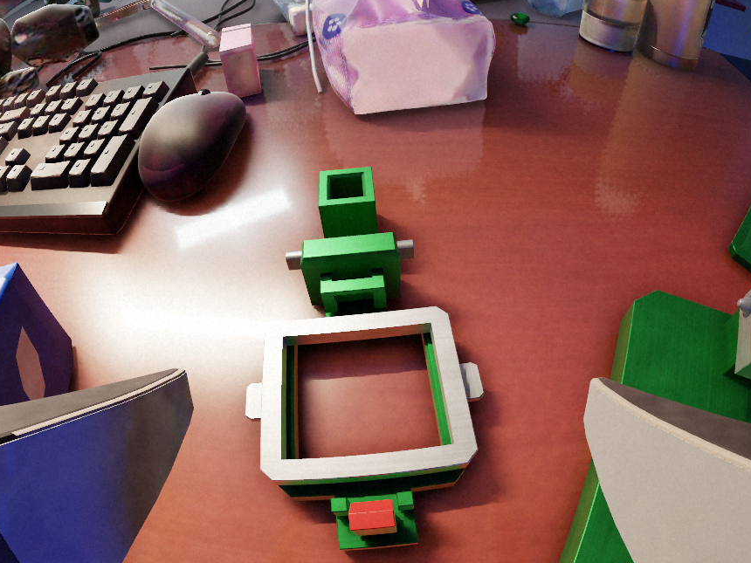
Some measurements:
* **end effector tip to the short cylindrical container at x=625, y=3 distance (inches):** 16
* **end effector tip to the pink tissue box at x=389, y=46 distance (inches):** 9
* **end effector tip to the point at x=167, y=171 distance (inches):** 7
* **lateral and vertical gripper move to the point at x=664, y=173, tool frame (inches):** 7 to the right, then 2 up
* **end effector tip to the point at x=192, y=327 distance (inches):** 5
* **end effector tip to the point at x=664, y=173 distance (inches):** 9
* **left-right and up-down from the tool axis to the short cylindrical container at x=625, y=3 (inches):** 8 to the right, then 8 up
